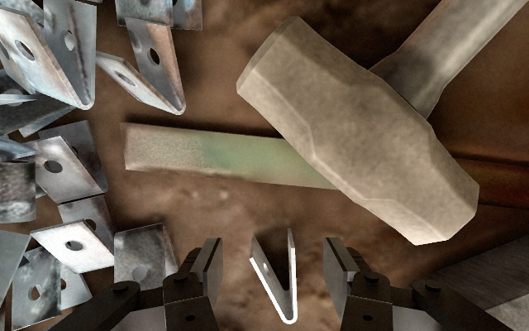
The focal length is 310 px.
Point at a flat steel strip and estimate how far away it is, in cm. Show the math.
Pixel: (235, 165)
Edges: (226, 179), (231, 133)
Size in the image = √((231 - 226)² + (179 - 133)²) = 46 px
Actual size ≈ 2.7 cm
Distance = focal length × actual size / size in the image = 310 × 2.7 / 46 = 18.2 cm
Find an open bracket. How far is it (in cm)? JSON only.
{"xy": [72, 78], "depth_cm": 13.7}
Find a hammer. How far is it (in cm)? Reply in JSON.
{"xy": [378, 141], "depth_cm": 12.6}
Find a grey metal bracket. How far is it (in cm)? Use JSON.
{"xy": [278, 294], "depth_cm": 17.4}
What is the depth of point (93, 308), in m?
0.093
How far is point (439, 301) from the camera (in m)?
0.095
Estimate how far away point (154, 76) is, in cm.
15.9
